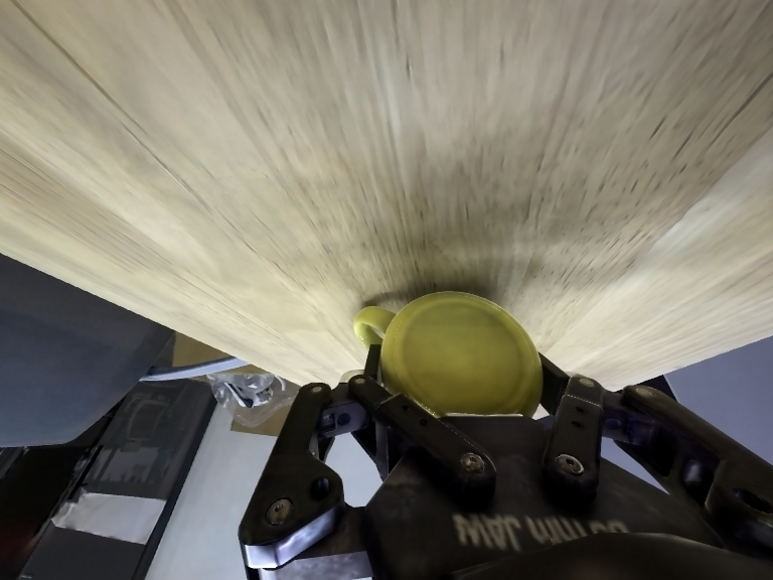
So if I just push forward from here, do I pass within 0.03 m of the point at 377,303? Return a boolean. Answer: false
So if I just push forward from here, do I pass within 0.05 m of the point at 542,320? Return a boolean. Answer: false
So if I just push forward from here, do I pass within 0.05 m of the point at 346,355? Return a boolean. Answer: false
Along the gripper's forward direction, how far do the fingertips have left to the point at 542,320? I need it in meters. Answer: 0.022 m
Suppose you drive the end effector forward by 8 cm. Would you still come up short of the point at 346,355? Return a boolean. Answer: true
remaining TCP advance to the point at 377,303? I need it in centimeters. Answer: 1.6 cm
